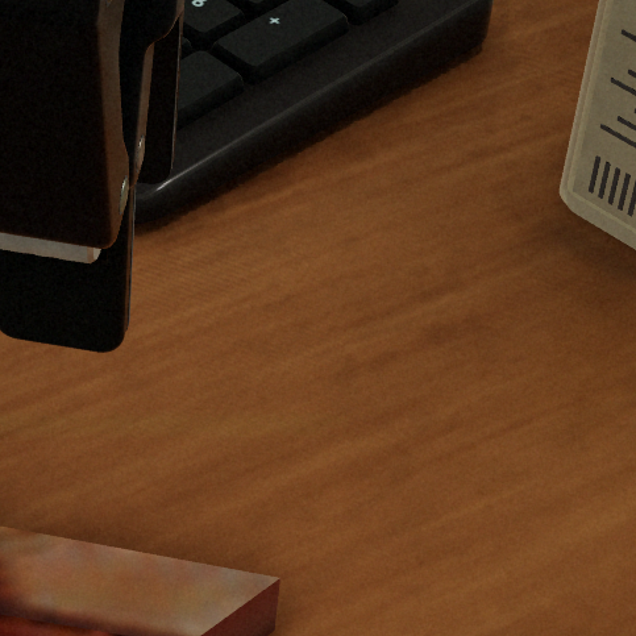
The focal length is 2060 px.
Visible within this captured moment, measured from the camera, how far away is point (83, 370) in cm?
46.2

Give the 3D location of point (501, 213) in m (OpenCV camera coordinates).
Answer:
(0.046, -0.026, 0.517)

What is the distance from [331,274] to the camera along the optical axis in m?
0.49

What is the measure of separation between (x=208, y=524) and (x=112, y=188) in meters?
0.16

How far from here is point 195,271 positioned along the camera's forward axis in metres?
0.49

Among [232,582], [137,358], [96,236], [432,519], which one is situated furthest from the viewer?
[137,358]

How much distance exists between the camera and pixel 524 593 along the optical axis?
0.42 metres

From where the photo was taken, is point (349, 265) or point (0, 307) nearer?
point (0, 307)

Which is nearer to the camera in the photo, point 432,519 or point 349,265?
point 432,519

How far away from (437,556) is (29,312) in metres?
0.13

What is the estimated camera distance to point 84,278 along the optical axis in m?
0.33

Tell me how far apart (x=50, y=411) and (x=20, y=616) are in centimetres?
7.4

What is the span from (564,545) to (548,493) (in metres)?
0.01

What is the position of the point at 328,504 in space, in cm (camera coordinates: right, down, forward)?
(0.2, 4.0, 43.8)

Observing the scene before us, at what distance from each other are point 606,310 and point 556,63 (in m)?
0.10

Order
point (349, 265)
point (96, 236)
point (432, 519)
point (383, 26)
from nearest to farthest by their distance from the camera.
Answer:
1. point (96, 236)
2. point (432, 519)
3. point (349, 265)
4. point (383, 26)

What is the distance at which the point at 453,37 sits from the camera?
0.55 m

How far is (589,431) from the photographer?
1.516ft

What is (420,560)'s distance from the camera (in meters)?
0.43

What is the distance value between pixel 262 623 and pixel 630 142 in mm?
158

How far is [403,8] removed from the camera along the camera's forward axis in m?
0.55

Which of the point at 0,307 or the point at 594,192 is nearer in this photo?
the point at 0,307

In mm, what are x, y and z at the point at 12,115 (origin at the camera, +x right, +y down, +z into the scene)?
(-40, -26, 267)
